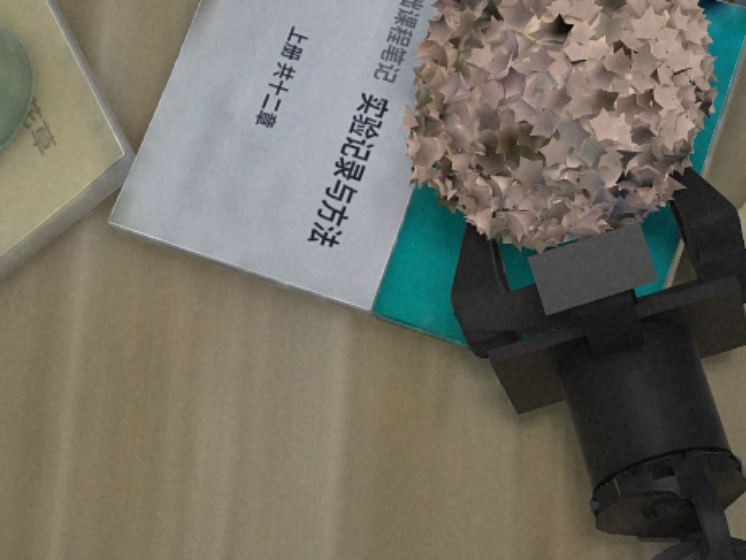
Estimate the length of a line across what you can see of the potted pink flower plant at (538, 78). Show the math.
True size ≈ 11.2 cm
Edge pixels: (424, 38), (695, 135)
Size in pixels = √((695 - 424)² + (135 - 38)²) = 288 px
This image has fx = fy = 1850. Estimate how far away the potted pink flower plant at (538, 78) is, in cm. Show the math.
Depth = focal length × true size / size in pixels = 1850 × 11.2 / 288 = 71.9 cm
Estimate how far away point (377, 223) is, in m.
0.878
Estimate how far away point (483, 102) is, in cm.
69.5
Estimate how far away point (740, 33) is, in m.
0.865
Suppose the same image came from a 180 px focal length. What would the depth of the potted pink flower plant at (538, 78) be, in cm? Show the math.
Depth = focal length × true size / size in pixels = 180 × 11.2 / 288 = 7.0 cm
